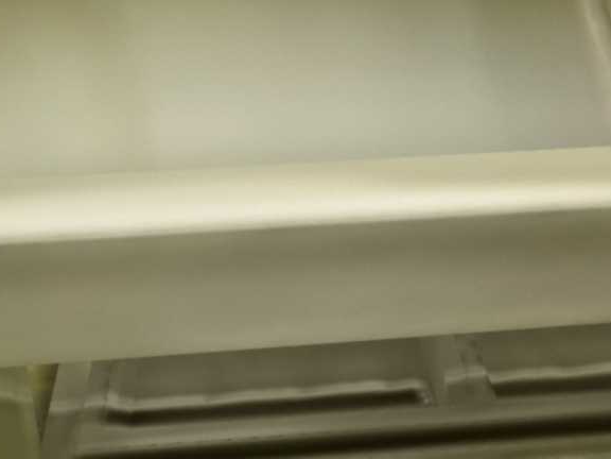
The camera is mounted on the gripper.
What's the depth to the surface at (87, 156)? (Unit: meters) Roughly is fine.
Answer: Roughly 0.12 m.
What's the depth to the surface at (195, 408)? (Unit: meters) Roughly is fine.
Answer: Roughly 0.29 m.
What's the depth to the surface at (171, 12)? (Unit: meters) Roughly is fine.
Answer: Roughly 0.14 m.
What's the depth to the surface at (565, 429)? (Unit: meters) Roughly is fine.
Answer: Roughly 0.24 m.
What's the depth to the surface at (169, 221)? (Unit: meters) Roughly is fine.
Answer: Roughly 0.07 m.
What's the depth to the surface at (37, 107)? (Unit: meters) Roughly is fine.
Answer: Roughly 0.13 m.
